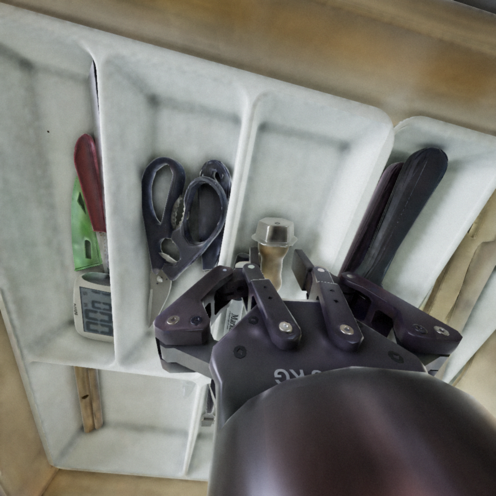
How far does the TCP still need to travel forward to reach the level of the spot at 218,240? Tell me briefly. 0.3in forward.
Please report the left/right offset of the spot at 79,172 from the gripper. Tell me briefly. For the spot at 79,172: 7.0in left.
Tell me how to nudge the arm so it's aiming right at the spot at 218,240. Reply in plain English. Needs 2.1in left and 0.5in up to point at the spot at 218,240.
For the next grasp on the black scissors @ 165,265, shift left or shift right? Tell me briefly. Going by the photo, left.
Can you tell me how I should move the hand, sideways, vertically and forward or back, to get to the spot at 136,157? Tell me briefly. Move the gripper 4.6in left, 3.4in up and 0.4in forward.
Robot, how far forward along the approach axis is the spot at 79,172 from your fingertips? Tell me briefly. Estimated 0.8in.
